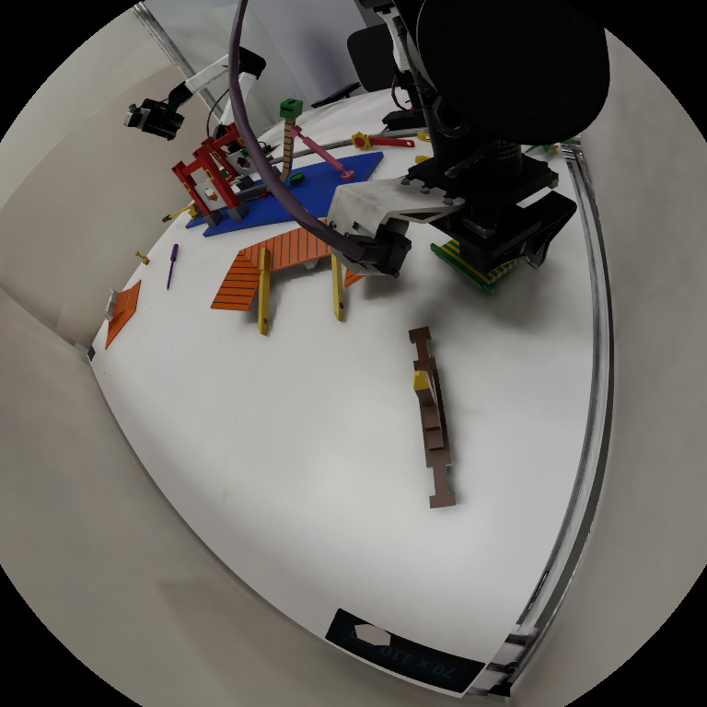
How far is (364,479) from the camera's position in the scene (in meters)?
0.197

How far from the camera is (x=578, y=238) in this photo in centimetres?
21.5

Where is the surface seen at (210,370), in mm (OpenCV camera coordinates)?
(-176, 21, 318)

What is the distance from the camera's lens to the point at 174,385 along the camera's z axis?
13.24 inches

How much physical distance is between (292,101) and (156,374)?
45.7 cm

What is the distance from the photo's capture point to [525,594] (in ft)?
0.376

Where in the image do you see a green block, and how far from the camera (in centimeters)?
(289,110), 29.0 centimeters

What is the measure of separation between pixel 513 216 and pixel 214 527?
35.0 centimetres

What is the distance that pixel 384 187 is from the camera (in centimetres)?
15.1

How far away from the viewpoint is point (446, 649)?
11.1 centimetres

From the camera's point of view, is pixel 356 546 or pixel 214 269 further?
pixel 214 269

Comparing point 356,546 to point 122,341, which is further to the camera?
point 122,341

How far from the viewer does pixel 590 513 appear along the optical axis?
0.142 meters

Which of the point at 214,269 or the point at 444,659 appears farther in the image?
the point at 214,269

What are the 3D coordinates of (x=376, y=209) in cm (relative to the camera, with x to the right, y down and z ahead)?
(1.1, -7.2, 12.9)

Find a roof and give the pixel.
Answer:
[243,272]

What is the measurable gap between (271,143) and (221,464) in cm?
102.5

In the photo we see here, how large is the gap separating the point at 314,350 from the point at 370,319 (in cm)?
6.1

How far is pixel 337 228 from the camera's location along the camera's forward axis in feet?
0.526
